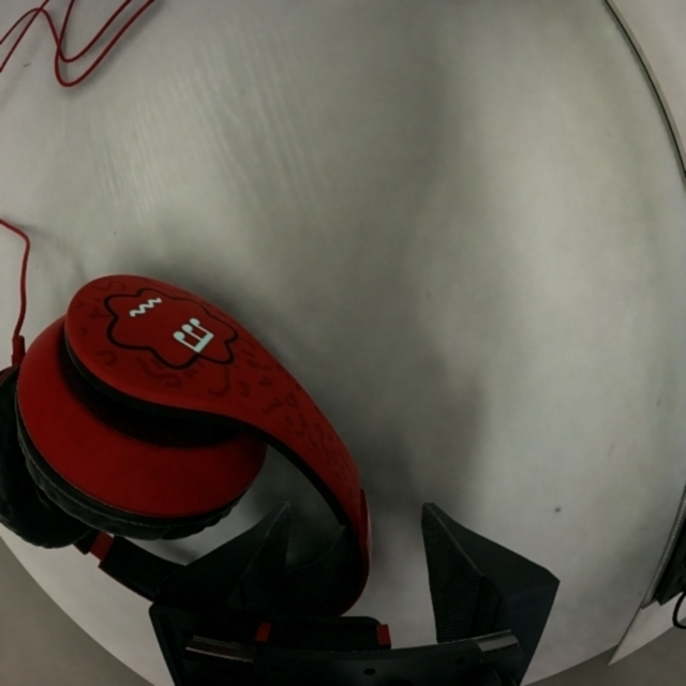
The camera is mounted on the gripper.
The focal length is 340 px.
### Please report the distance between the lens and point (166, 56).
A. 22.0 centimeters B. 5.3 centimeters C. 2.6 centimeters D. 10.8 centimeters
D

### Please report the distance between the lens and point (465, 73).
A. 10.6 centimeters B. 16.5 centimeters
A

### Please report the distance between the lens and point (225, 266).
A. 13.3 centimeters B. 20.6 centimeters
A

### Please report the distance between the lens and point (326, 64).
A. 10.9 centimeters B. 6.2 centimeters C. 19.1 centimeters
A

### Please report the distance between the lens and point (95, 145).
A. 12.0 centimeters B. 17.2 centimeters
A

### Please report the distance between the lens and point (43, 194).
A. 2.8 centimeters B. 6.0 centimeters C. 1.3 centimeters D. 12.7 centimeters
D

